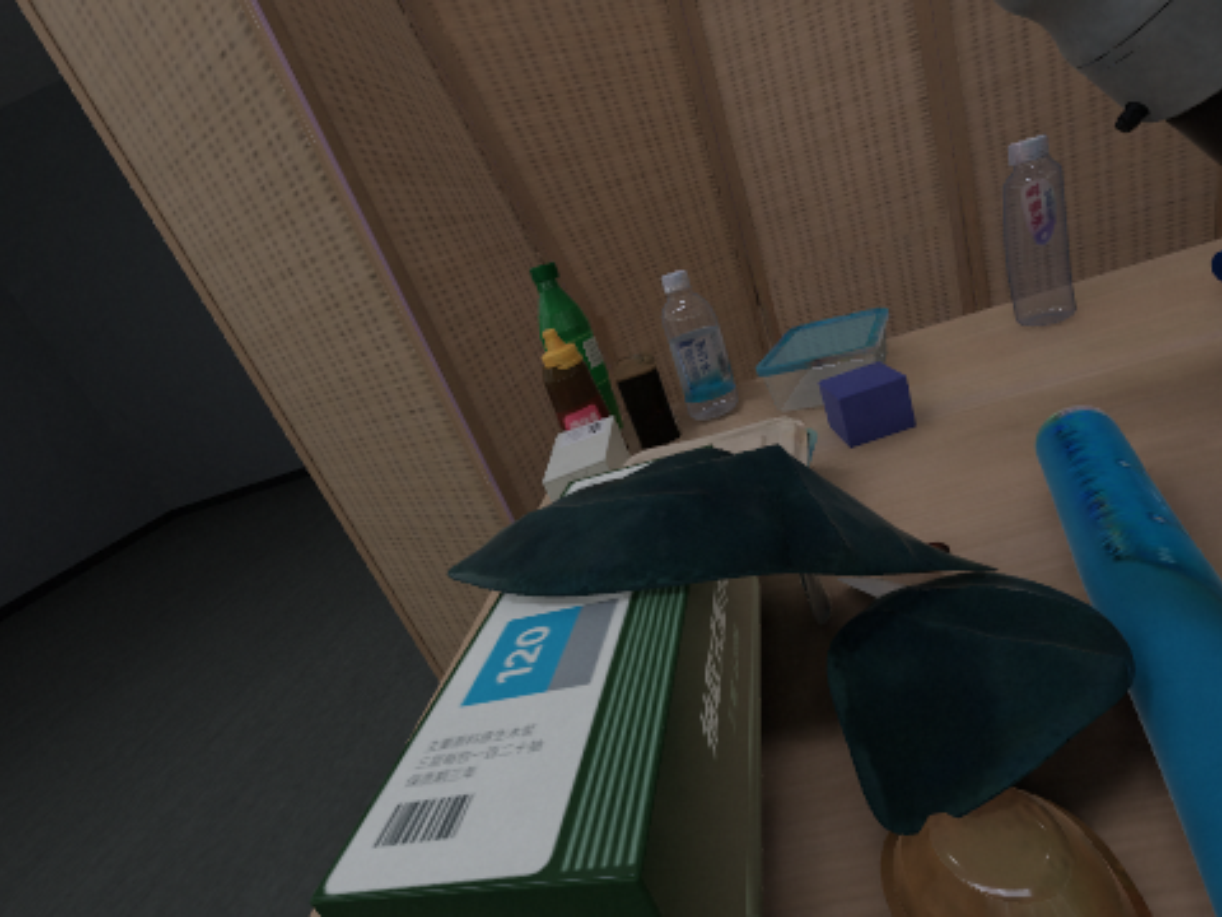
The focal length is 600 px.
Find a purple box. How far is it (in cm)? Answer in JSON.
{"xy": [859, 403], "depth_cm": 49.2}
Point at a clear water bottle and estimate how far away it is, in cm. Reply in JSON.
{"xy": [701, 334], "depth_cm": 65.3}
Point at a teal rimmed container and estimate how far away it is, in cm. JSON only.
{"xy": [866, 334], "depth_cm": 61.0}
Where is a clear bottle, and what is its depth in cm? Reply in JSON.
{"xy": [1045, 194], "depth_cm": 56.8}
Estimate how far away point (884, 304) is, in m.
1.484
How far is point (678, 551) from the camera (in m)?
0.221
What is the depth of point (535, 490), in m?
0.926
